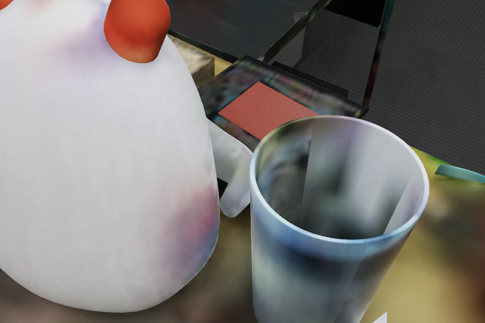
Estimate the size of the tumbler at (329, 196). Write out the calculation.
Actual size ≈ 13.7 cm
Edges: (257, 321), (372, 123)
Apparent size = sqrt((372 - 257)^2 + (321 - 123)^2) = 229 px
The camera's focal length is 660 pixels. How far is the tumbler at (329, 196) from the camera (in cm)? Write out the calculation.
Distance from the camera = focal length * actual size / apparent size = 660 * 13.7 / 229 = 39.5 cm
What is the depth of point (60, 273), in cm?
35.0
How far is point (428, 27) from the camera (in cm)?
198.4
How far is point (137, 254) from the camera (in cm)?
33.3
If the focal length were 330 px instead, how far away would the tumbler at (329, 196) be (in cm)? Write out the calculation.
Distance from the camera = focal length * actual size / apparent size = 330 * 13.7 / 229 = 19.7 cm
